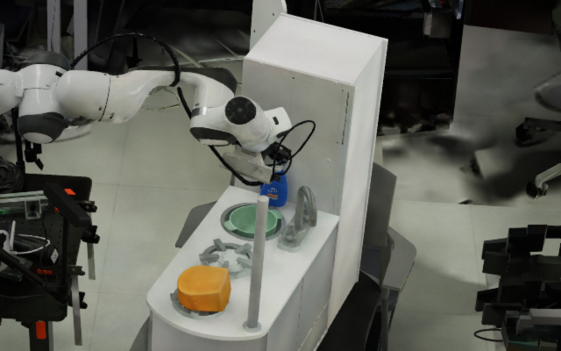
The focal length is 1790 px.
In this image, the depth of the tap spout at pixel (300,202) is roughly 14.3 feet.
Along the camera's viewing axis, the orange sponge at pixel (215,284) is 13.4 feet out.
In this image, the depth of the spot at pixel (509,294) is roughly 14.9 feet.
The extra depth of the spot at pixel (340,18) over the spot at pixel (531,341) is 4.1 feet.
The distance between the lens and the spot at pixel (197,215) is 15.9 feet.
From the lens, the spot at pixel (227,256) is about 14.1 feet away.
